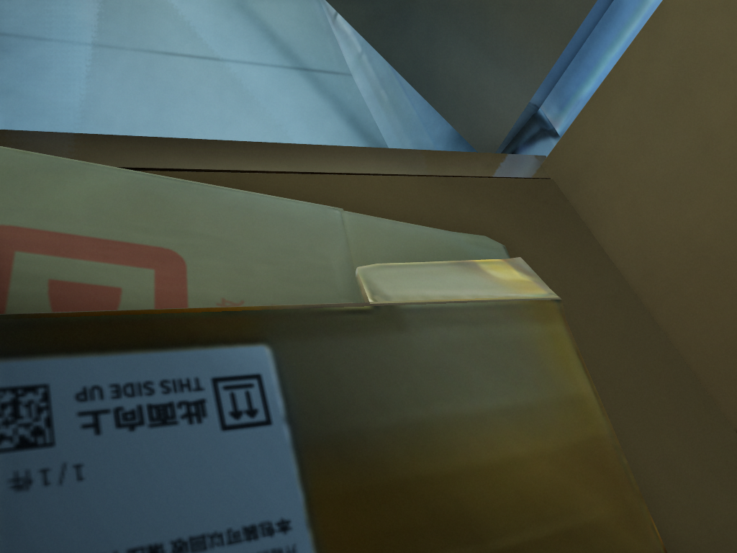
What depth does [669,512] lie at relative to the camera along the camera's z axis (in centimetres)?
28.0

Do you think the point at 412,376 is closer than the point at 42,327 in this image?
No

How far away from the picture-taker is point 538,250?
1.168ft

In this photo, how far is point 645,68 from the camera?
354mm

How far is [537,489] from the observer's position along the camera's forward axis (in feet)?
0.717

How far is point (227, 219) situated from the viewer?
0.275 m

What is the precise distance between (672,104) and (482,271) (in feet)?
0.471

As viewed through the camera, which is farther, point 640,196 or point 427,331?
point 640,196

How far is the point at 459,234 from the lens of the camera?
329 millimetres

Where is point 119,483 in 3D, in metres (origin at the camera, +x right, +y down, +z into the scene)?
(-0.054, 0.045, 0.165)

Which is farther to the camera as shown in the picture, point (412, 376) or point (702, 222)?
point (702, 222)

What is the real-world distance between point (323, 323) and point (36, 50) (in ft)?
1.059

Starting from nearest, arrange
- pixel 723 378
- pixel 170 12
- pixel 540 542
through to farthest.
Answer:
pixel 540 542 < pixel 723 378 < pixel 170 12

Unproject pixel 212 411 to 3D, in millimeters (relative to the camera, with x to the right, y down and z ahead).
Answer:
(-37, 32, 183)

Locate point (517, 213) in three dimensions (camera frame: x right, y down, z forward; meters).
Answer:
(0.072, -0.031, 0.370)

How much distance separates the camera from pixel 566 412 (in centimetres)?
23.9

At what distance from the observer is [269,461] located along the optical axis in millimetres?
184

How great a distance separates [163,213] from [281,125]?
23.5 centimetres

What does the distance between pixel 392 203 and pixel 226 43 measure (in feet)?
0.826

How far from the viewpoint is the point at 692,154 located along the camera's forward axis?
337mm

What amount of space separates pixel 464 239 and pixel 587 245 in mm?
83

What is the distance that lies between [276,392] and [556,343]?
0.342ft

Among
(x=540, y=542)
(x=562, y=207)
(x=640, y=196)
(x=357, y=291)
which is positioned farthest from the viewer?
(x=562, y=207)
